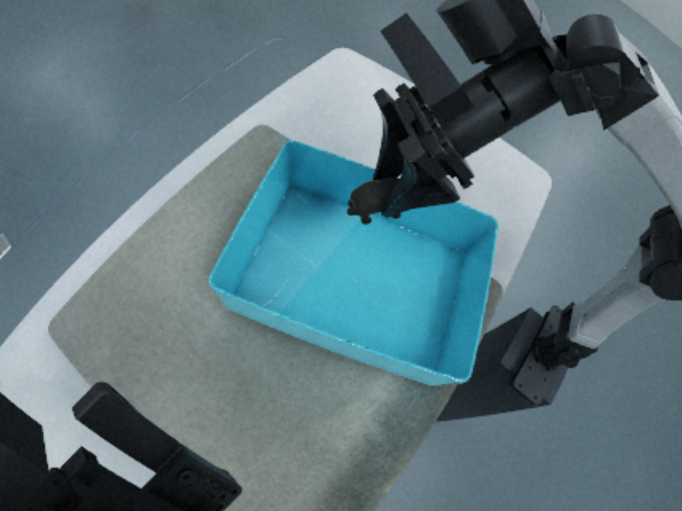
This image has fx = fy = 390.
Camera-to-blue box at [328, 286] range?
21.3 inches.

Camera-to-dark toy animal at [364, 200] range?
15.0 inches.

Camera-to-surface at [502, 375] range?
26.8 inches.

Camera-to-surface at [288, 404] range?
18.4 inches.

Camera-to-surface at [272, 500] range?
16.2 inches.

